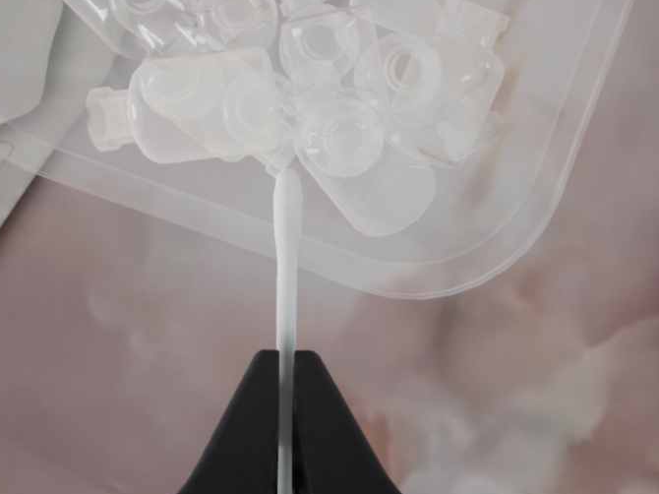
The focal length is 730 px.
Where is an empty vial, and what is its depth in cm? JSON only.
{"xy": [206, 113], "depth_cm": 13.4}
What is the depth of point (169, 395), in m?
0.216
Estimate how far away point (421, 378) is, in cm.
21.8
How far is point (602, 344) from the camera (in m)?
0.218
